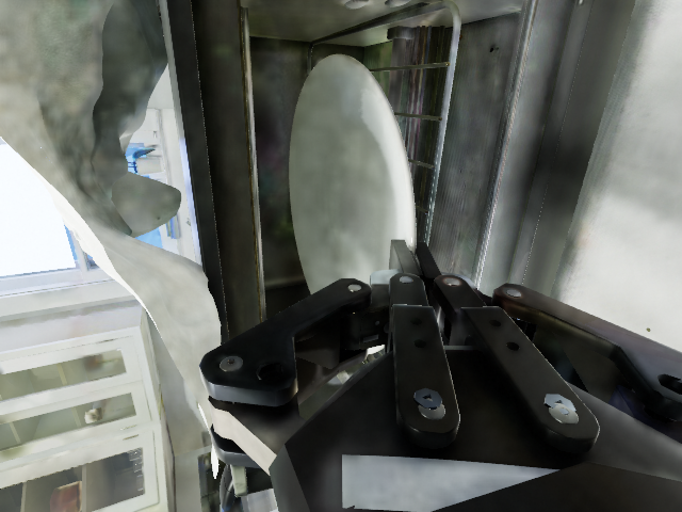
In the direction the fingers point, how far is the oven rack @ 455,44 ahead of the jaws? In centimetres, please. Answer: 4 cm.
What's the image-vertical offset of the oven rack @ 455,44 from the gripper's line in the wrist camera? In centimetres, please. Answer: 9 cm up.
Compute the lateral displacement of the oven rack @ 455,44 from the center of the fingertips. In centimetres, please. Answer: 2 cm right.
